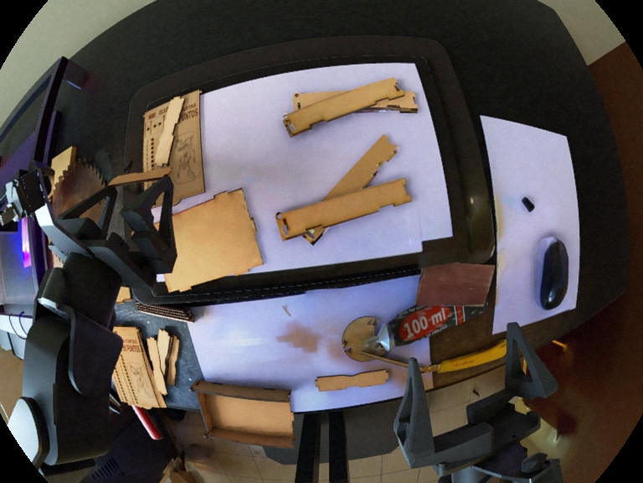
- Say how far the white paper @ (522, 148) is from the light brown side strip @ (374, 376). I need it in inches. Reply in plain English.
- ~14.7 inches
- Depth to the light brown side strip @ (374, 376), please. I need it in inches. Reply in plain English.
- 10.6 inches.
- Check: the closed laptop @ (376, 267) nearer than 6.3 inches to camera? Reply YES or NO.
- NO
